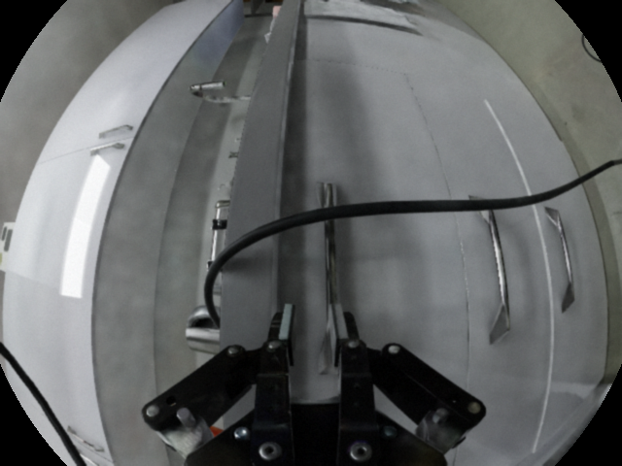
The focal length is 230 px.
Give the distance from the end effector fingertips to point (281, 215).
about 118 mm

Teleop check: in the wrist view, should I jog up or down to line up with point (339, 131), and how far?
up by 140 mm

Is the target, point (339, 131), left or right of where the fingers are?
right

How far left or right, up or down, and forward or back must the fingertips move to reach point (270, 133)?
left by 40 mm / up by 130 mm / forward by 98 mm

